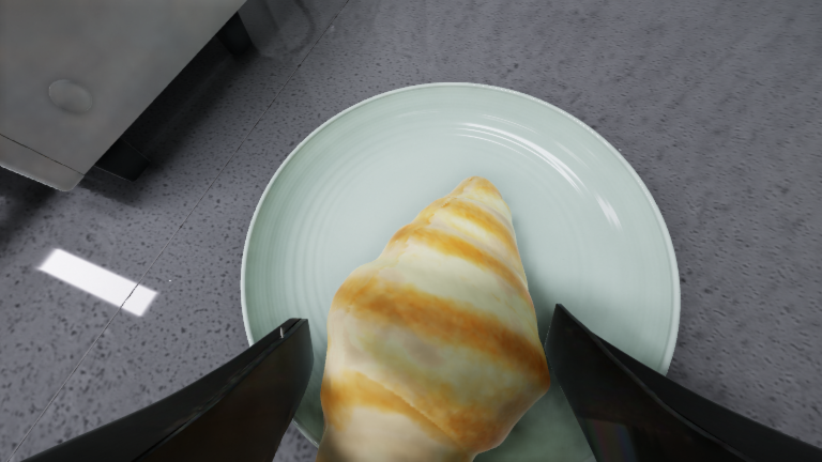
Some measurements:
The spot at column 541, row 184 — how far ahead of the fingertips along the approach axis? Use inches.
2.7 inches.
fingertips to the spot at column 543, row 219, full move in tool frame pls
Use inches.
2.6 inches right, then 1.3 inches up, then 2.2 inches forward.
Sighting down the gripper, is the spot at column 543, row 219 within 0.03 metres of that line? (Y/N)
N.
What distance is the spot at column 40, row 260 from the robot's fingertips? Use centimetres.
24.9 centimetres.
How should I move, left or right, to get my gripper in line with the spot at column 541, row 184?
Right.
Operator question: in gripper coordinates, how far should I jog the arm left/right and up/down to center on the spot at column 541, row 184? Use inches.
2.6 inches right, then 2.0 inches up.
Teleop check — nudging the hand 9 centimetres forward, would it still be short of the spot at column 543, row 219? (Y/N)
N.
